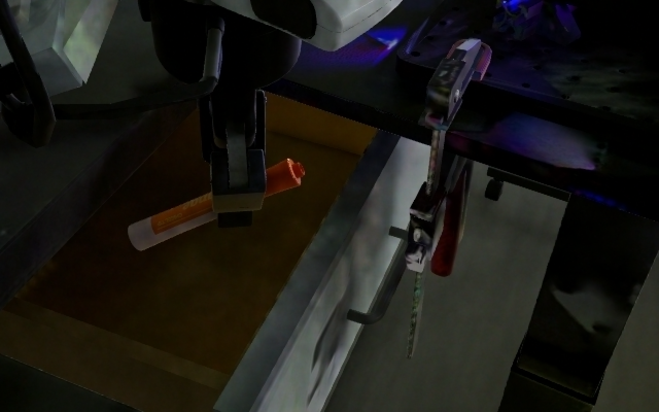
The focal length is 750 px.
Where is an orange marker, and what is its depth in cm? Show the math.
Location: (172, 222)
Edge pixels: (167, 210), (177, 234)
Size in pixels = sqrt((177 - 167)^2 + (234 - 210)^2) = 26 px
Real size: about 1.7 cm
Distance = focal length * real size / size in pixels = 750 * 1.7 / 26 = 49.0 cm
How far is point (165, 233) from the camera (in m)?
0.47
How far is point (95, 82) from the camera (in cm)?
55.5
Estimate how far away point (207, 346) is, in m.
0.58
